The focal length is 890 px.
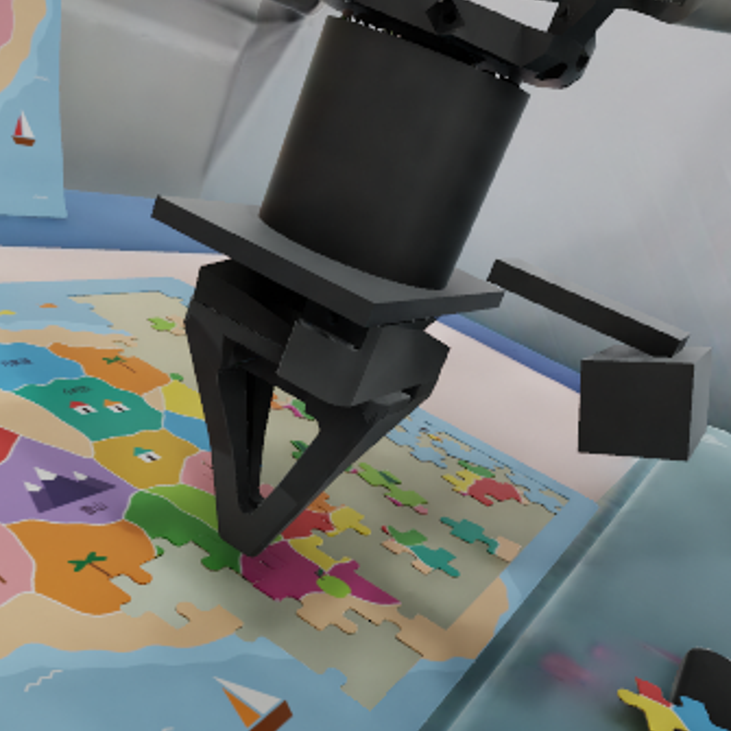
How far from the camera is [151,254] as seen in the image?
62.3 cm

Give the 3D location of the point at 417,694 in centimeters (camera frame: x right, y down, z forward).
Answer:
(1.5, 9.7, 25.6)

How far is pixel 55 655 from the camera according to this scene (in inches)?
8.29

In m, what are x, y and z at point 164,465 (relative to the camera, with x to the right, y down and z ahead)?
(-0.076, 0.038, 0.327)

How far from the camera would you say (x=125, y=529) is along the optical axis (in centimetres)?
27.7

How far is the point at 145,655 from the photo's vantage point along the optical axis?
0.735ft

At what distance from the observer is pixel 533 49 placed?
0.706 ft

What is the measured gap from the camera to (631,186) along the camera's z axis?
768 mm

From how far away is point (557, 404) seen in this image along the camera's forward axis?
25.90 inches

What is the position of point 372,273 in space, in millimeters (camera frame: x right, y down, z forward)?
(1, -23, 231)

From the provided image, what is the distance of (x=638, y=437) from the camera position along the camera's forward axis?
21.0cm

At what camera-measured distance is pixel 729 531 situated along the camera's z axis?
463 millimetres

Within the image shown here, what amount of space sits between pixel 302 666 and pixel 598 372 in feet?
0.38
